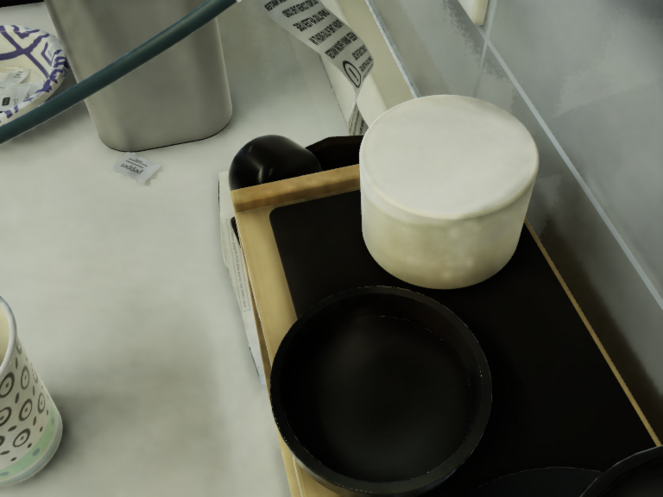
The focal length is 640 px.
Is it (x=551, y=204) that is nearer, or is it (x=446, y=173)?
(x=446, y=173)

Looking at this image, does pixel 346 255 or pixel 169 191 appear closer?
pixel 346 255

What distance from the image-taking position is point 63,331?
457mm

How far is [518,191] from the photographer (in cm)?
21.4

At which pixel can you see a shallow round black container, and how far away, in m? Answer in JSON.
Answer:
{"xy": [380, 391], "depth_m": 0.215}

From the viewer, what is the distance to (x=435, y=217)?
0.21 metres

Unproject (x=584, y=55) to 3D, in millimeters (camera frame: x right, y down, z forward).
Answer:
(98, -75, 249)

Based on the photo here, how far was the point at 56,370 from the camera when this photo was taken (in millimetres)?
439

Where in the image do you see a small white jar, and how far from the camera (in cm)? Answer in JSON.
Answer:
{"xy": [466, 161], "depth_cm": 22.3}

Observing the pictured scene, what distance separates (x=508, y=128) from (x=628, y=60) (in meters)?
0.05

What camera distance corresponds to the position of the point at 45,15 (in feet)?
2.29

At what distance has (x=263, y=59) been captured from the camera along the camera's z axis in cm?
64.5

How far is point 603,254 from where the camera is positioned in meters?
0.27

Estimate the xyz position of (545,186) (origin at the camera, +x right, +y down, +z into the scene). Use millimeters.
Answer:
(100, -29, 302)

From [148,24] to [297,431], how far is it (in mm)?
371

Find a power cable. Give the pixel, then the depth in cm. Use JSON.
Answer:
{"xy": [211, 10], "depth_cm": 31.5}

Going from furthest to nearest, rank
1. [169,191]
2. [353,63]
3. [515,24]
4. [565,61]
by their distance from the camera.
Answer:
[169,191]
[353,63]
[515,24]
[565,61]

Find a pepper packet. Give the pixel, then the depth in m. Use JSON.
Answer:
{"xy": [140, 173], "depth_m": 0.548}

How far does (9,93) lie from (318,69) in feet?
0.96

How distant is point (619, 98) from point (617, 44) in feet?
0.06

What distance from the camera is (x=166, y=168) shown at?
0.55 metres
